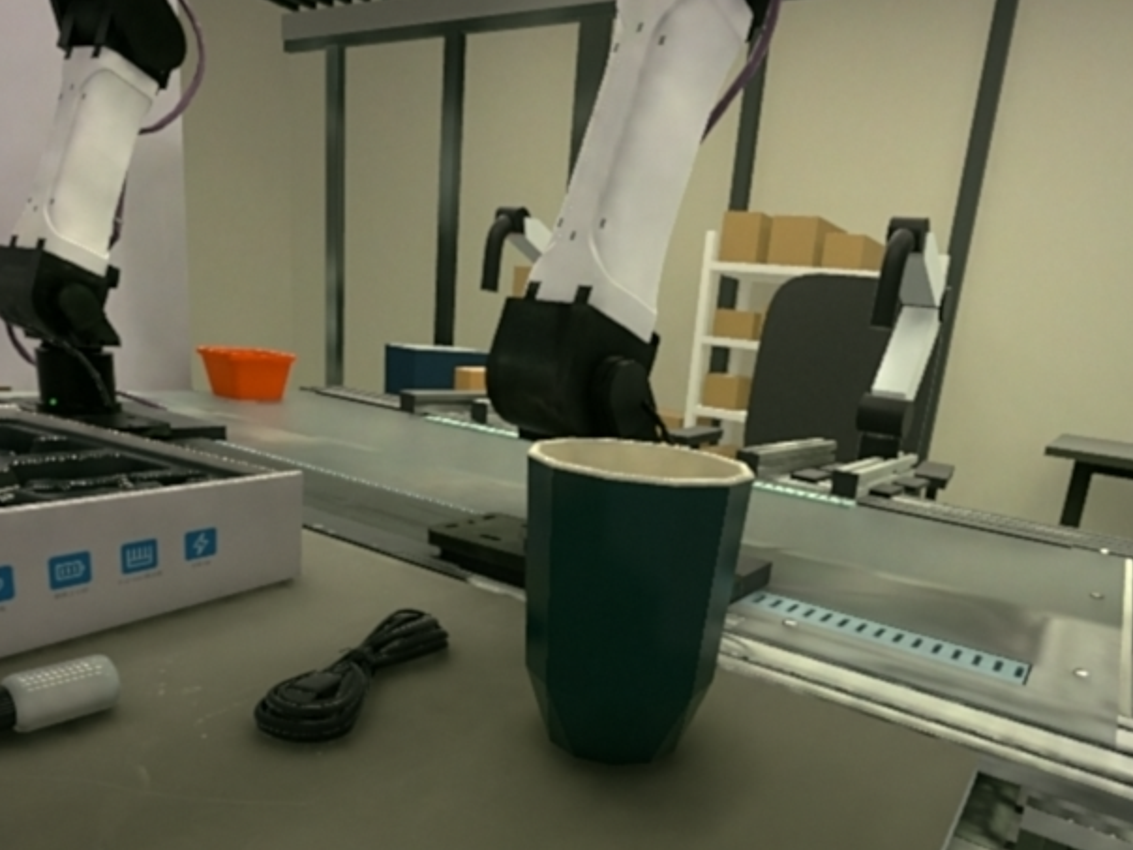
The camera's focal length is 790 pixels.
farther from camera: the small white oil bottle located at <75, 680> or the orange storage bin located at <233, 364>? orange storage bin
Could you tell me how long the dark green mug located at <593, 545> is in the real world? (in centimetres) 12.9
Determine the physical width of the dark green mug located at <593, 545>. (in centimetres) 7.5
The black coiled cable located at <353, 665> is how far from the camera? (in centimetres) 32.9
